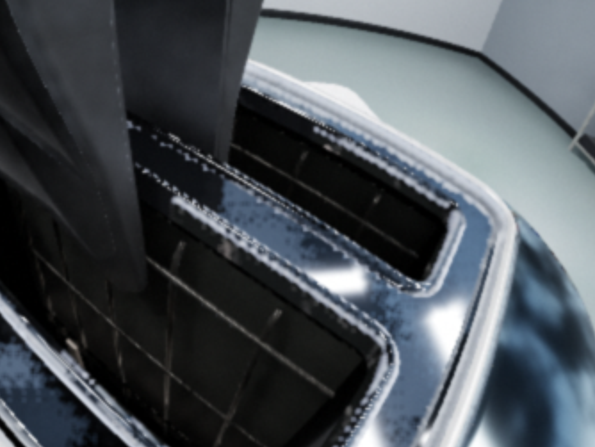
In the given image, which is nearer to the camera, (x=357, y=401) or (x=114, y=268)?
(x=357, y=401)

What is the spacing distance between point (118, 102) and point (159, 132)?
1.21 inches

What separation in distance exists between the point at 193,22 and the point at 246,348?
7.4 cm

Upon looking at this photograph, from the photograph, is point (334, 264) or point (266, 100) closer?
point (334, 264)

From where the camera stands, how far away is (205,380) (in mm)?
115

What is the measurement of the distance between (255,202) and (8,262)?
5.47 inches

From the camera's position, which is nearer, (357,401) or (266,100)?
(357,401)

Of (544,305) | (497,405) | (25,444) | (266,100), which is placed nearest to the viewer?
(25,444)

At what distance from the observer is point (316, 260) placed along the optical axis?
7.7cm

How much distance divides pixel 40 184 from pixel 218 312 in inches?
2.05

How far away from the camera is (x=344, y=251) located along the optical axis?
80 millimetres

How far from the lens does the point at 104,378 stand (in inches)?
7.12

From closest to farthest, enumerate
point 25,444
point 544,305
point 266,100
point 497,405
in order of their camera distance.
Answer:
point 25,444 → point 497,405 → point 544,305 → point 266,100

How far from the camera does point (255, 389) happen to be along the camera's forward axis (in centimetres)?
10.1

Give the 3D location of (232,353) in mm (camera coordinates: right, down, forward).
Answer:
(-16, 32, 98)

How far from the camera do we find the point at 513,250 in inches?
3.74

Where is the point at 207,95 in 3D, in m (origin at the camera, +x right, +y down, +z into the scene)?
(-0.019, -0.028, 0.087)

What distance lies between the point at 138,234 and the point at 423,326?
2.31 inches

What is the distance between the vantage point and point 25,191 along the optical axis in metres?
0.082

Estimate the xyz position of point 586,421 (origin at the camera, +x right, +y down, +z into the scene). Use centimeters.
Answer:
(6.3, 3.8, 6.7)

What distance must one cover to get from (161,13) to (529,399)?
0.109 metres

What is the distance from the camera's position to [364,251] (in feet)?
0.260

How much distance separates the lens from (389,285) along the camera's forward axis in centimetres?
7.7
